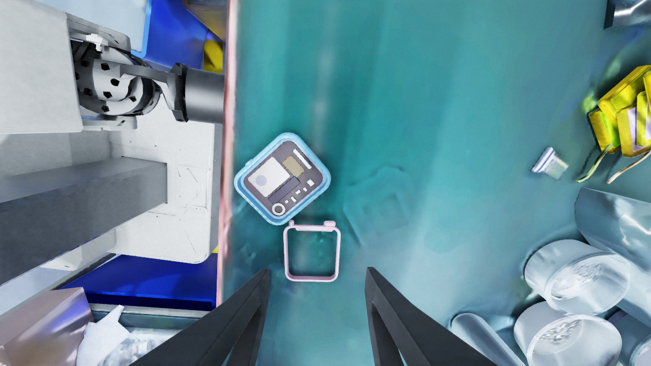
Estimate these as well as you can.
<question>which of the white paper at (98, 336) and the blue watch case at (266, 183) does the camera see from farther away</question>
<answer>The white paper.</answer>
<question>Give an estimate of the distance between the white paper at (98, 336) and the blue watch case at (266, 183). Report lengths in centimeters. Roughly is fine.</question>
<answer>About 84 cm.</answer>
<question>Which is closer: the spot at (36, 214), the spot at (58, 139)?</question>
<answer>Closer: the spot at (36, 214)</answer>
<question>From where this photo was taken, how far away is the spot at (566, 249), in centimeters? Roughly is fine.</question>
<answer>14 cm from the camera.</answer>
